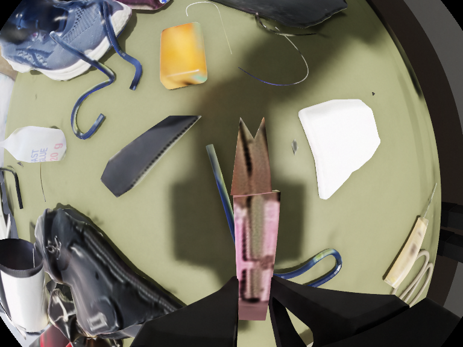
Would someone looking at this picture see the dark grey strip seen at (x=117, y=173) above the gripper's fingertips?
yes
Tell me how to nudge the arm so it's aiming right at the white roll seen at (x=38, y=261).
0.263 metres left / 0.051 metres down
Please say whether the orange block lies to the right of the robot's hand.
no
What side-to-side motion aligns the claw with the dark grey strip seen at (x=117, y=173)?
0.118 metres left
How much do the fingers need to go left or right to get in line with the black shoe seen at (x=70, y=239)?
0.163 metres left
